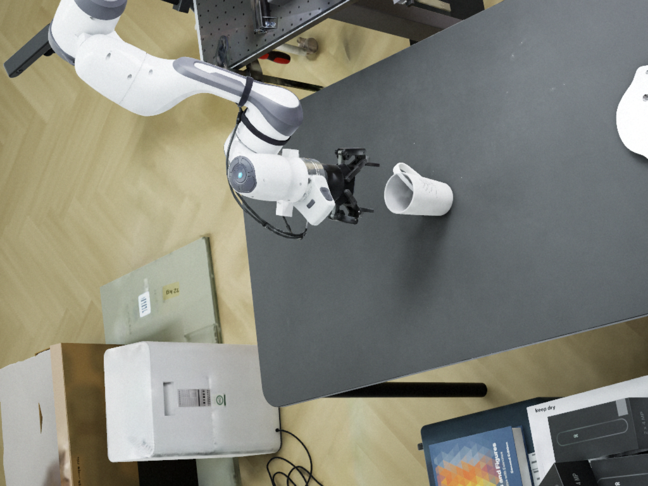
Operator: Depth of the white mug at pixel column 435, row 201 from the viewer?
[A] 2.75 metres
[B] 1.34 metres
[C] 5.63 metres
[D] 11.53 metres
Robot: A
Operator: The white box at pixel column 162, row 416 or the spot at column 619, row 326, which one's closer?
[A] the spot at column 619, row 326
[B] the white box at pixel column 162, row 416
Robot: A
Operator: Now determine: the spot at column 288, row 373 or the spot at column 149, row 441, which is farther from the camera?
[A] the spot at column 149, row 441
[B] the spot at column 288, row 373
Robot: A
Operator: Please tell me the depth of the spot at column 347, row 131 as seen from the camera.
[A] 0.56 metres
[B] 1.73 metres
[C] 0.99 metres
[D] 3.04 metres
Robot: D
